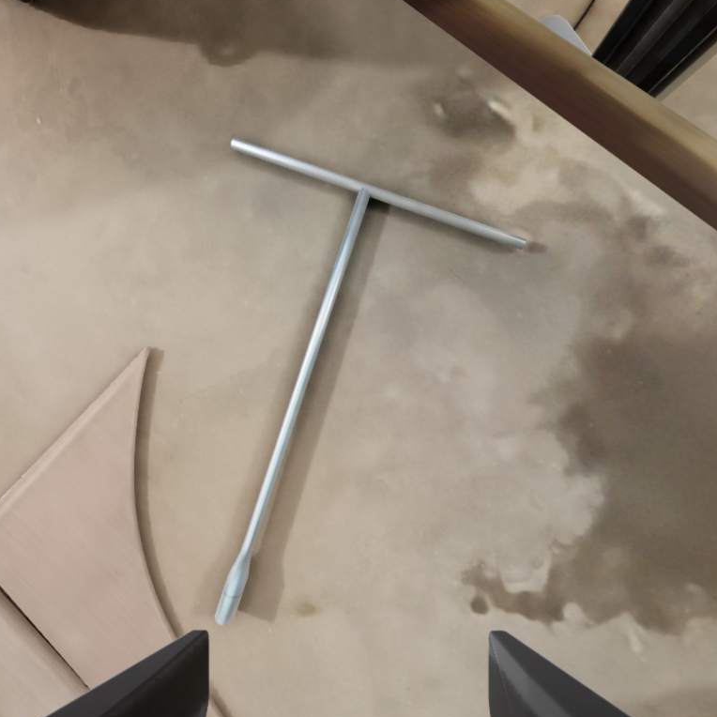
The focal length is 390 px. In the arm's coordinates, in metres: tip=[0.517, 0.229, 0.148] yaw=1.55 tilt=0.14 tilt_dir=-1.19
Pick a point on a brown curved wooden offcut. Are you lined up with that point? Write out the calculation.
Brown curved wooden offcut: at (92, 548)
Going straight down, the gripper lands at: (397, 410)
Offset right in the picture ≈ -0.216 m
Offset up in the picture ≈ -0.107 m
Picture right, in the arm's axes = (cos(yaw), sin(yaw)) = (cos(1.55), sin(1.55)) = (0.021, 1.000)
Picture up, in the arm's axes = (-sin(yaw), cos(yaw)) = (-1.000, 0.021)
Move = offset right * picture right + offset up * picture up = -0.216 * (0.021, 1.000) + (-0.107) * (-1.000, 0.021) = (0.102, -0.218) m
New position = tip + move = (0.517, 0.229) + (0.102, -0.218) = (0.619, 0.011) m
Length of the move = sqrt(0.102^2 + (-0.218)^2) = 0.241 m
Lined up (within 0.02 m)? 0.241 >= 0.02, so no
